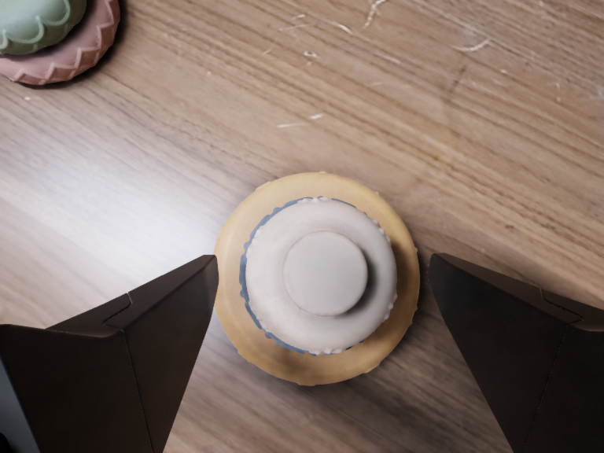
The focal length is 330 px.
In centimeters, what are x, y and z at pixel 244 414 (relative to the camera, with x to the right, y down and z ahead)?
(-2.6, 8.5, 15.1)

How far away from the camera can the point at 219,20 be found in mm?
180

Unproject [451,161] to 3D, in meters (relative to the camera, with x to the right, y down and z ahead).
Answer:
(0.076, -0.033, 0.171)

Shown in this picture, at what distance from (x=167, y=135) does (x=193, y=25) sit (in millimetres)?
63

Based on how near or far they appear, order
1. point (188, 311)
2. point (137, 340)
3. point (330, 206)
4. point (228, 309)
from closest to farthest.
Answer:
point (137, 340) → point (188, 311) → point (330, 206) → point (228, 309)

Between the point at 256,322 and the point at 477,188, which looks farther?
the point at 477,188

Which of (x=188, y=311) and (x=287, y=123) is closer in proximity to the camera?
(x=188, y=311)

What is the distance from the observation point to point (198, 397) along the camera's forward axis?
0.499 ft

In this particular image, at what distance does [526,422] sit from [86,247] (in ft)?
0.588

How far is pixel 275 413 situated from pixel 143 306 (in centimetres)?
10.8

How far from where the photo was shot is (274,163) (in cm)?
16.9

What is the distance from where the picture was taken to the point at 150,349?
6.9cm

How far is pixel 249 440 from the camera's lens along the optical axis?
5.90 inches

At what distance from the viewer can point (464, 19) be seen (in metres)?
0.184

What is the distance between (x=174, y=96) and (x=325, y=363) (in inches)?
5.89

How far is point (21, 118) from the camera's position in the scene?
6.69 inches

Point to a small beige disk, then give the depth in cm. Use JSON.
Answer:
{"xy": [310, 248], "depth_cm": 10.0}

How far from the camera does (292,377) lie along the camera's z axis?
0.139 metres
